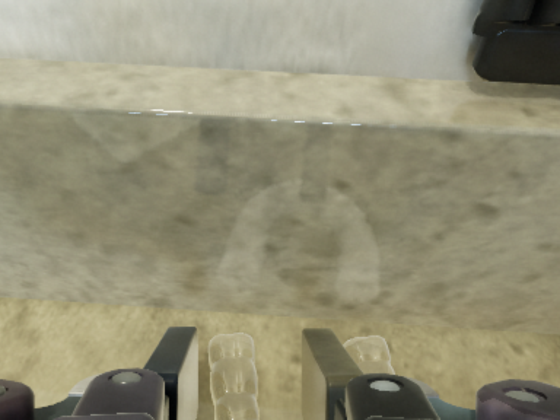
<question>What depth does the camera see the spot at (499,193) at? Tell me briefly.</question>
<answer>Along the camera's viewing axis, the spot at (499,193) is 4.6 in out.</answer>
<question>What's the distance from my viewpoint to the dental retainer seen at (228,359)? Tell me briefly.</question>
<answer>The estimated depth of the dental retainer seen at (228,359) from the camera is 5.5 in.</answer>
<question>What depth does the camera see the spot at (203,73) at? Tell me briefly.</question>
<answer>Seen from the camera, the spot at (203,73) lies at a depth of 4.4 in.</answer>
